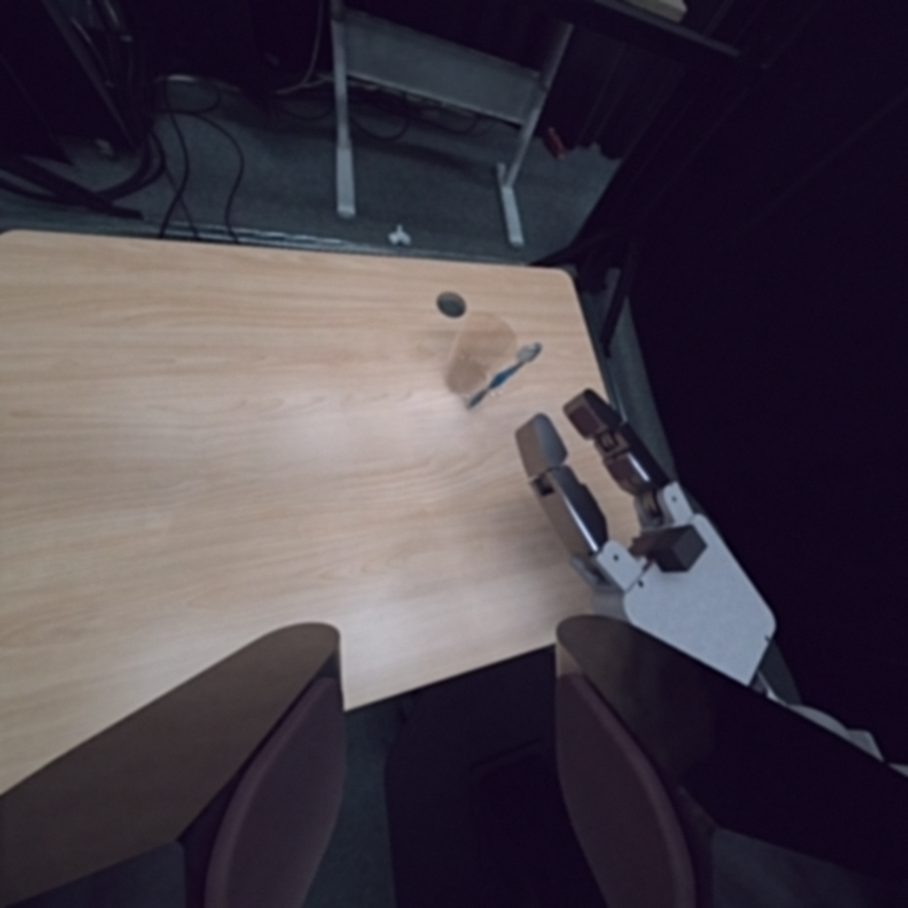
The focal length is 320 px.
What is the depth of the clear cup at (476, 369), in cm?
42.0
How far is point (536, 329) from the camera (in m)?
0.551
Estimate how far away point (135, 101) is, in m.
1.074
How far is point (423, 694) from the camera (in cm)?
68.9
